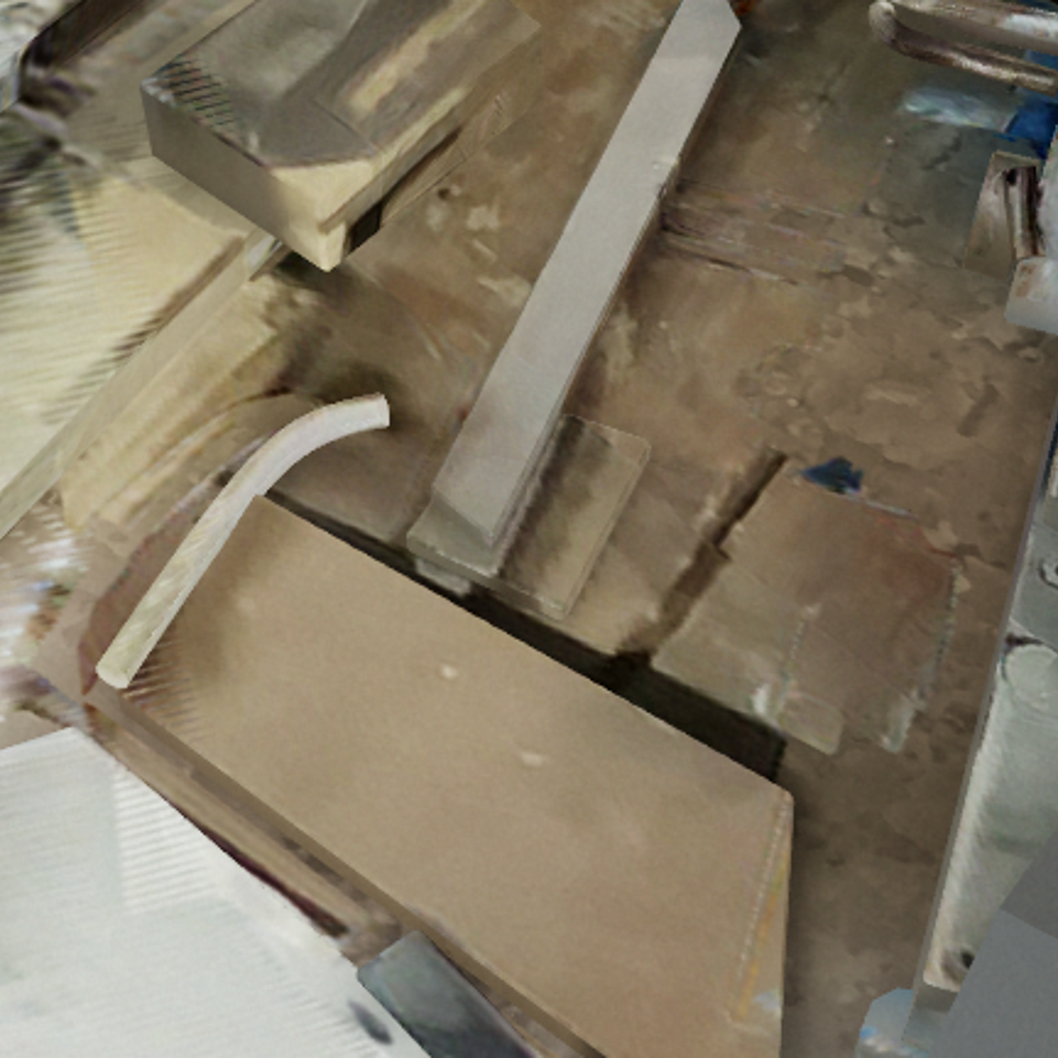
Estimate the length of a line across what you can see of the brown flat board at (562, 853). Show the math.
Physical size ≈ 17.1 cm
Edges: (164, 630), (783, 978)
Apparent size = √((783 - 164)² + (978 - 630)²) = 710 px
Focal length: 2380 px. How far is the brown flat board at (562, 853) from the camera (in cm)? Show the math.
Distance from the camera = focal length × physical size / apparent size = 2380 × 17.1 / 710 = 57.3 cm
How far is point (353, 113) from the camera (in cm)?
63.8
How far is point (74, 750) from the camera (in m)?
0.570
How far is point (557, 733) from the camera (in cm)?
56.4
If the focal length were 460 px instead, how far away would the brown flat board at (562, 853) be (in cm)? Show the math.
Distance from the camera = focal length × physical size / apparent size = 460 × 17.1 / 710 = 11.1 cm
